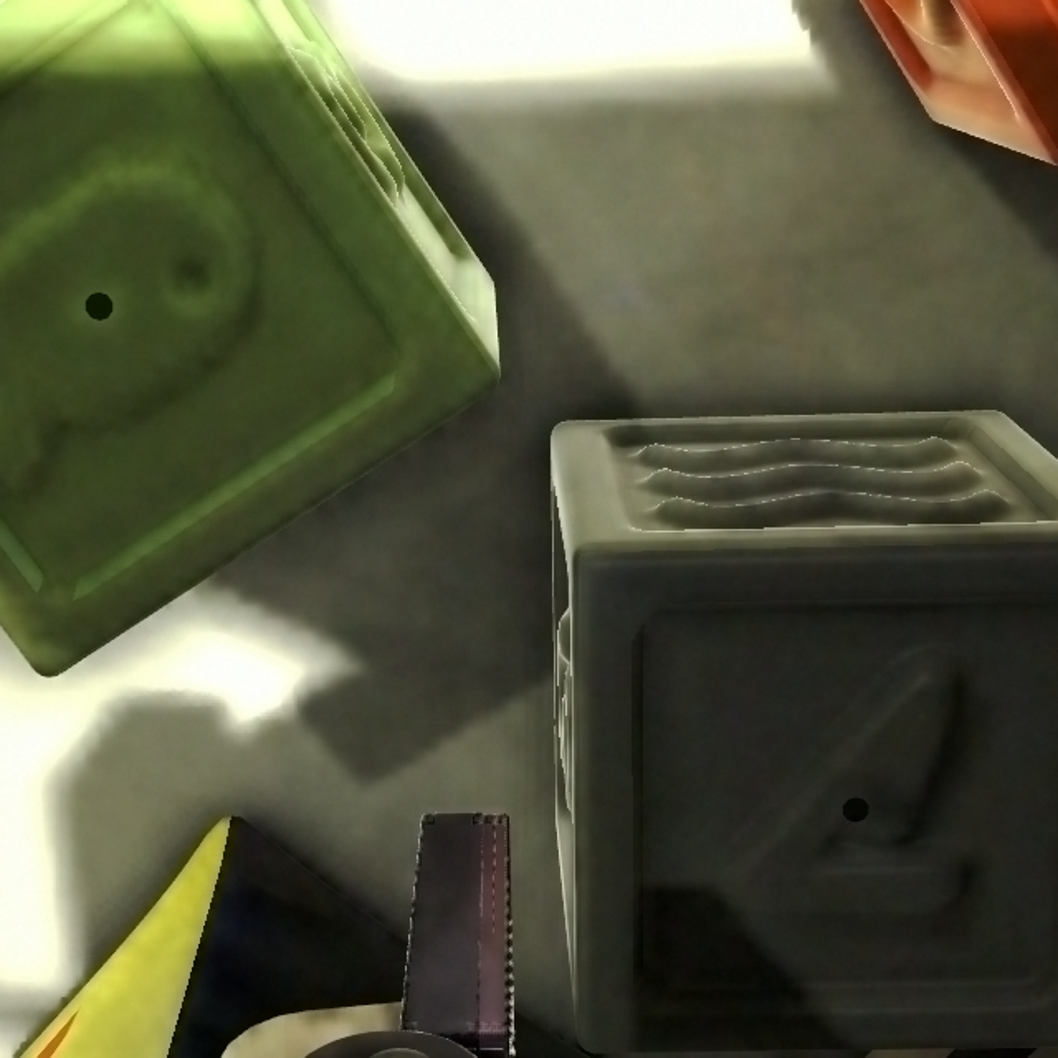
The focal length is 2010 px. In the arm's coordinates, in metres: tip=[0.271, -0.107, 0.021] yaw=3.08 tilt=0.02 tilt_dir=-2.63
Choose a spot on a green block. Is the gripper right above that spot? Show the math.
Green block: at (179, 290)
Going straight down, the gripper lands at: (864, 754)
Offset right in the image: about -0.063 m
Offset up in the image: about 0.046 m
Image right, in the arm's axes = (cos(yaw), sin(yaw)) = (cos(3.08), sin(3.08)) = (-0.998, 0.062)
Image up, in the arm's axes = (-sin(yaw), cos(yaw)) = (-0.062, -0.998)
Move = offset right * image right + offset up * image up = -0.063 * (-0.998, 0.062) + 0.046 * (-0.062, -0.998) = (0.060, -0.050) m
New position = tip + move = (0.271, -0.107) + (0.060, -0.050) = (0.331, -0.157) m
Distance to move = sqrt(0.060^2 + (-0.050)^2) = 0.078 m
Lined up (within 0.02 m)? 0.078 >= 0.02, so no
